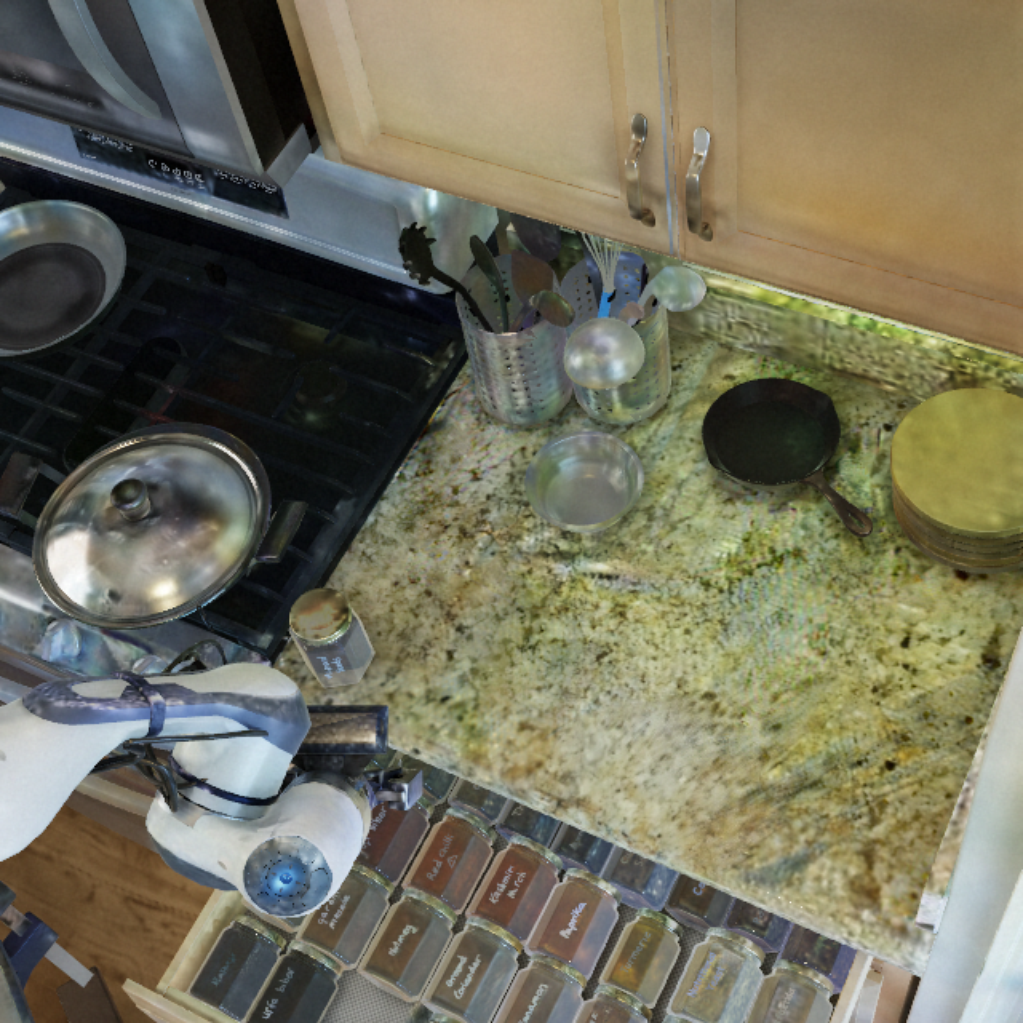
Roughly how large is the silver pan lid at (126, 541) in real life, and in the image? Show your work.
Physical size: about 26.8 cm
Edge pixels: (40, 585), (257, 476)
Size in the image = sqrt((257 - 40)^2 + (585 - 476)^2) = 243 px
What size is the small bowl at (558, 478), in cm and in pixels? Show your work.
Physical size: about 13.8 cm
Edge pixels: (524, 481), (644, 481)
Size in the image = 644 - 524 = 120 px
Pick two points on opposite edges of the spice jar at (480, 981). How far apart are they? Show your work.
Physical size: about 7.5 cm
Edge pixels: (441, 961), (503, 994)
Size in the image = sqrt((503 - 441)^2 + (994 - 961)^2) = 70 px
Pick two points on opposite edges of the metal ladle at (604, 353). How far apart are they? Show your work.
Physical size: about 8.5 cm
Edge pixels: (564, 353), (644, 353)
Size in the image = 644 - 564 = 80 px
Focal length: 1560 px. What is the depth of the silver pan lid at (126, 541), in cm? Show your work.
Depth = focal length * physical size / size in the image = 1560 * 26.8 / 243 = 172.0 cm
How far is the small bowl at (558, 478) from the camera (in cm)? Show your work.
Depth = focal length * physical size / size in the image = 1560 * 13.8 / 120 = 179.4 cm
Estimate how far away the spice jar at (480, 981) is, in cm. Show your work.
Depth = focal length * physical size / size in the image = 1560 * 7.5 / 70 = 167.1 cm
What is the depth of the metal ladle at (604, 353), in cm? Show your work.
Depth = focal length * physical size / size in the image = 1560 * 8.5 / 80 = 165.8 cm
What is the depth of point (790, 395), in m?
1.864
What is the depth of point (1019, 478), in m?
1.684
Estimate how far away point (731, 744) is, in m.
1.648
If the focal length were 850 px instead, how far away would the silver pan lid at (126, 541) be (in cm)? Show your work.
Depth = focal length * physical size / size in the image = 850 * 26.8 / 243 = 93.7 cm
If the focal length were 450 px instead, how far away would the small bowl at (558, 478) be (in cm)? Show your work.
Depth = focal length * physical size / size in the image = 450 * 13.8 / 120 = 51.8 cm
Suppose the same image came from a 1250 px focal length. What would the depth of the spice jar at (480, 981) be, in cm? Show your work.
Depth = focal length * physical size / size in the image = 1250 * 7.5 / 70 = 133.9 cm
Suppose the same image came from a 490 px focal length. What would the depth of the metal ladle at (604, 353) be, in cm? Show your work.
Depth = focal length * physical size / size in the image = 490 * 8.5 / 80 = 52.1 cm
